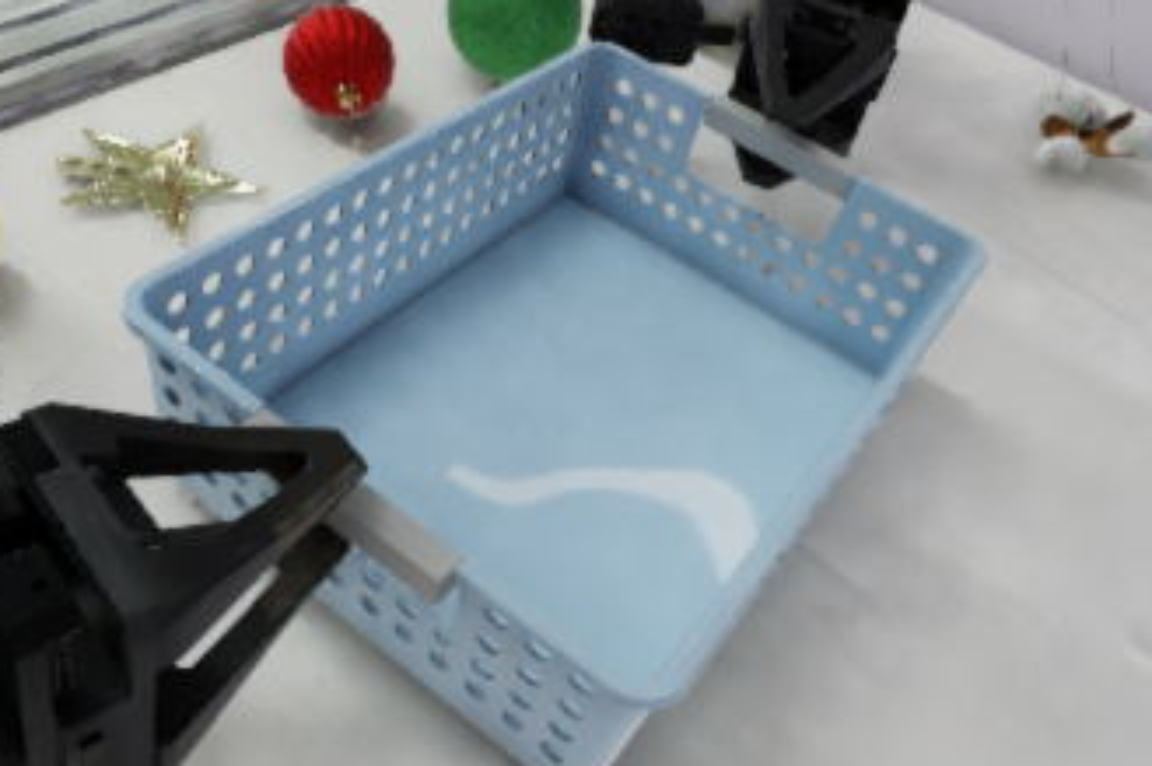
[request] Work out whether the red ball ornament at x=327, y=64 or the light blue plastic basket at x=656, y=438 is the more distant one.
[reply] the red ball ornament
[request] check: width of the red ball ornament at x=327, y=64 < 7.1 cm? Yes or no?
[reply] yes
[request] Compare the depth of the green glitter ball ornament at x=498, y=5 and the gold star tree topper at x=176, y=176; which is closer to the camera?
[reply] the gold star tree topper
